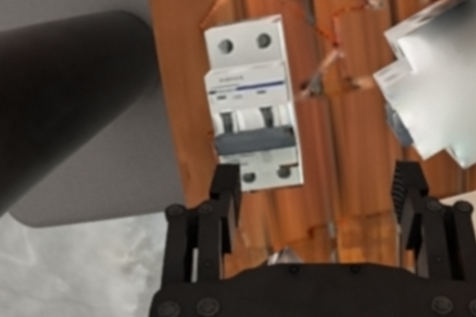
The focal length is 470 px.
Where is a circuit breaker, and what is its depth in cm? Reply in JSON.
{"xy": [263, 77], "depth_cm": 22.3}
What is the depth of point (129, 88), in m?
0.481
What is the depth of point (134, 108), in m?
0.618
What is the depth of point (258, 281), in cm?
11.6
